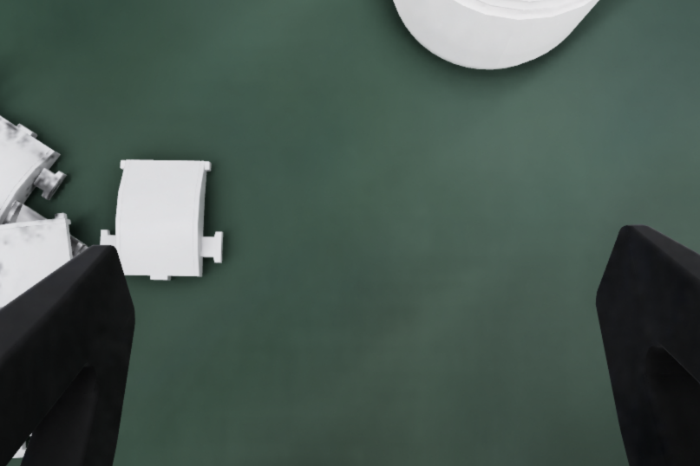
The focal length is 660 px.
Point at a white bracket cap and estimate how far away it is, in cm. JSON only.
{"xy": [146, 189], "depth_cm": 16.7}
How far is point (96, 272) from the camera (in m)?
0.077
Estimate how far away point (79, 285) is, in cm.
7.1
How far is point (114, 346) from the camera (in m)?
0.083
